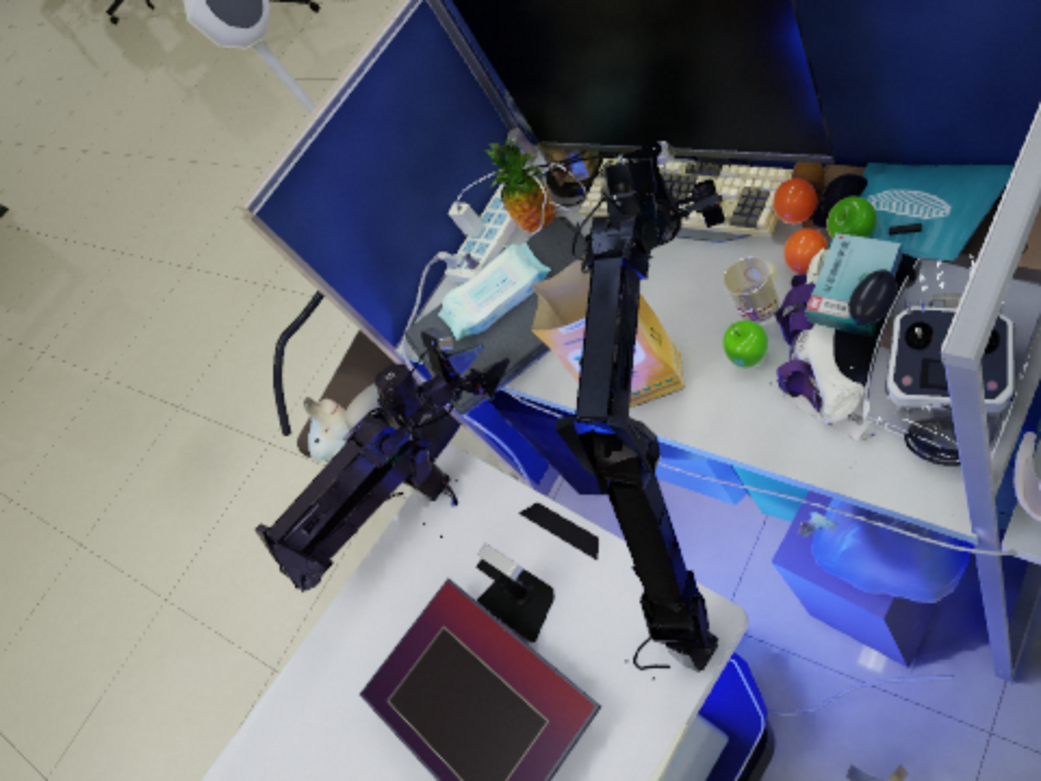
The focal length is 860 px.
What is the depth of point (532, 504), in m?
1.475
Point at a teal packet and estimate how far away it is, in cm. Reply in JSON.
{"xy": [922, 200], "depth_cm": 138.9}
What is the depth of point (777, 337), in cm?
145.3
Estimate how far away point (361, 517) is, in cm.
146.3
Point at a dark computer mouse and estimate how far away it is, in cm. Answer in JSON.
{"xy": [877, 302], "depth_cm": 126.6}
